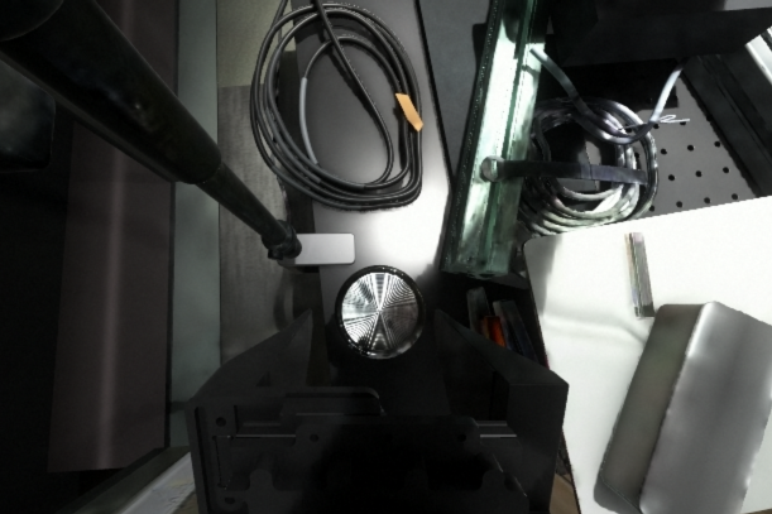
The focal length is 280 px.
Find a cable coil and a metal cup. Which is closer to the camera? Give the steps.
Cable coil: at (380, 28), depth ≈ 27.7 cm
Metal cup: at (377, 310), depth ≈ 17.9 cm
Compare the depths: 17.9 < 27.7
Closer: metal cup
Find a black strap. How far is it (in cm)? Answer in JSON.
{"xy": [600, 172], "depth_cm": 22.0}
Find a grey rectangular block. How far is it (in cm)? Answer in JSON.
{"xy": [714, 349], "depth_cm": 16.1}
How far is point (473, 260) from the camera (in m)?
0.203
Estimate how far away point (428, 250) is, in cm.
25.6
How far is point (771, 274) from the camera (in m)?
0.193
